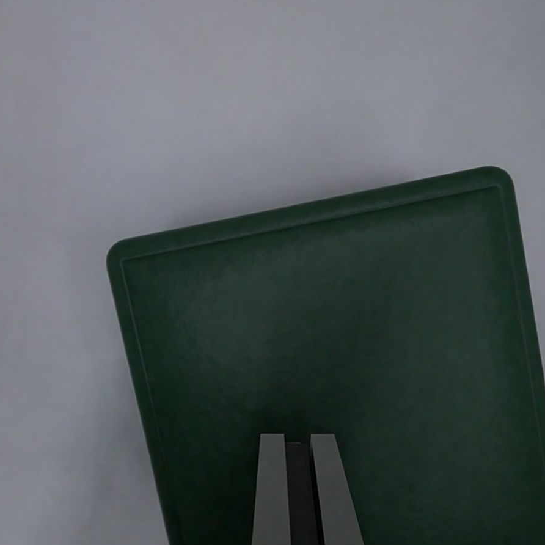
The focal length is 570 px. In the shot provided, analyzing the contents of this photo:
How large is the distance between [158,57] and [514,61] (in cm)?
13.1

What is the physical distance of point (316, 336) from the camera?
0.451 feet

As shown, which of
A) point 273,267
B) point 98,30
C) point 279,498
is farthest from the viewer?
point 98,30

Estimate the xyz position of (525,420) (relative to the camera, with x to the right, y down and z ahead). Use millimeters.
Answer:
(62, 36, 142)

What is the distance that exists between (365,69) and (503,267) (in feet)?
0.351

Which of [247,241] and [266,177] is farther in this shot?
[266,177]

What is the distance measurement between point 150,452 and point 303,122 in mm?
131

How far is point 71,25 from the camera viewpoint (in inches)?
8.28

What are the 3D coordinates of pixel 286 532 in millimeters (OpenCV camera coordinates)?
(2, 37, 80)

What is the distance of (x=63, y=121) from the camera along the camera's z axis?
8.40 inches

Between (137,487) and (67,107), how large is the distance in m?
0.150

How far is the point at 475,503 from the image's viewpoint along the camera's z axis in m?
0.142

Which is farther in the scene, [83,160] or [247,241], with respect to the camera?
[83,160]

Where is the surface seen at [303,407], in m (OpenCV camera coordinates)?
(0.008, 0.033, 0.139)

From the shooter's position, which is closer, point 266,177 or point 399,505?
point 399,505

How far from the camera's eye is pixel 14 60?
211mm

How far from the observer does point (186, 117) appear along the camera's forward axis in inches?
8.41

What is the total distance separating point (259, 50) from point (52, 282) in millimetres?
118

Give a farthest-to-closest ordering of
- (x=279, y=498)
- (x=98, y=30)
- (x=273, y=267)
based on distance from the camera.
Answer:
(x=98, y=30) → (x=273, y=267) → (x=279, y=498)

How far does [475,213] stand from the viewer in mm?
137

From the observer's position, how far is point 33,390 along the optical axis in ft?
0.727

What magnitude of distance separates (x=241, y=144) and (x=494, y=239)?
108 mm

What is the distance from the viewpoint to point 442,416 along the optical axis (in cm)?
14.0
